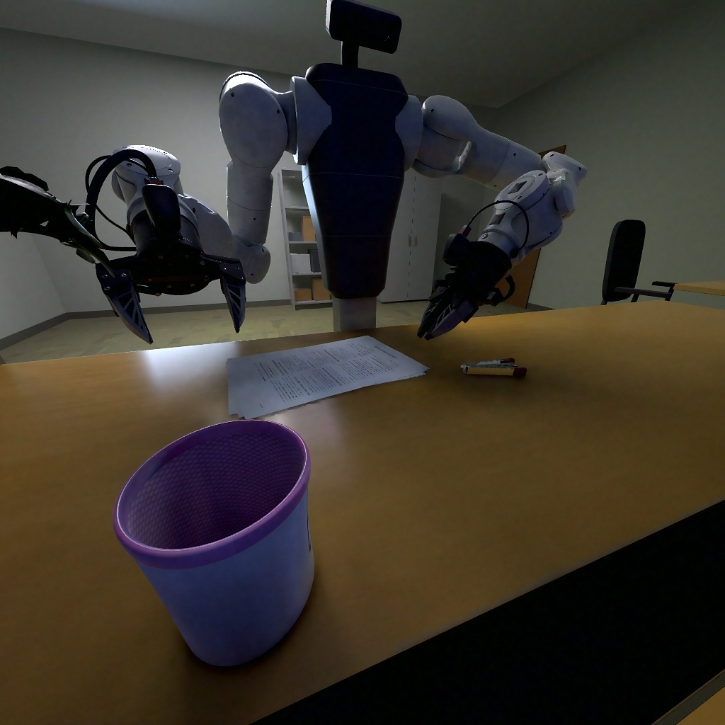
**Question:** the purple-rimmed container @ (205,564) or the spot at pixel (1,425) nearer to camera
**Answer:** That would be the purple-rimmed container @ (205,564).

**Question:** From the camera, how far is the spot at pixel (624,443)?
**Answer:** 30.6 centimetres, roughly.

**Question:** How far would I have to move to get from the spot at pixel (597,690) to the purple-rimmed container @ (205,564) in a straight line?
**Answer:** Just about 20.2 centimetres.

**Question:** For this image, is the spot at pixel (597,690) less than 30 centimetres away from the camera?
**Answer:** Yes.

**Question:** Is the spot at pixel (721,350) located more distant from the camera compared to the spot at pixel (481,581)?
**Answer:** Yes.

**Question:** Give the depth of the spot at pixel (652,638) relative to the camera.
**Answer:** Roughly 15.9 centimetres from the viewpoint.

